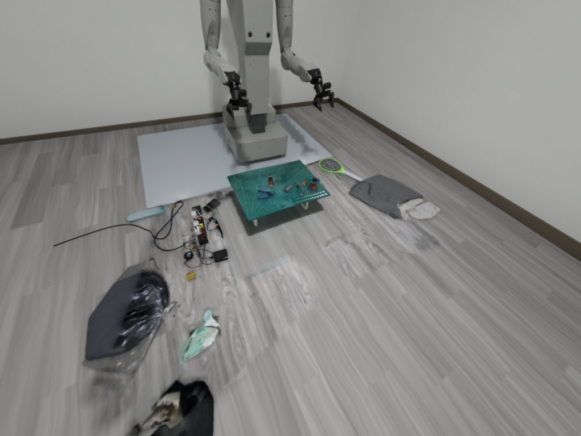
Input: What's the length of the vector from the grey cushion located at column 377, row 194 to the fly swatter racket located at column 329, row 166? Answer in centimetres. Return JSON.
Output: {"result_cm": 56}
Input: Judging from the image, how far is the plastic bag located at column 201, row 336 from the green cutting mat located at column 241, row 184? Answer in centimetres. Return JSON.
Output: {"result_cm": 91}
Input: From where the camera stands, is the white bag located at column 424, row 209 or the fly swatter racket located at column 329, row 166 closer? Return JSON.
Output: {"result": "white bag"}
Input: Estimate the distance between the camera and the green cutting mat located at column 241, row 184. Answer in centimetres. Return JSON.
Output: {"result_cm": 133}
Input: In terms of distance from the camera, by what margin does the grey cushion located at column 377, row 194 exceed the plastic bag located at column 201, row 336? Answer in centimetres. Return JSON.
Output: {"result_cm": 77}
Input: Looking at this photo, what's the depth of the spot at pixel column 144, row 395? Answer in centimetres. Return JSON.
Output: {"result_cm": 82}
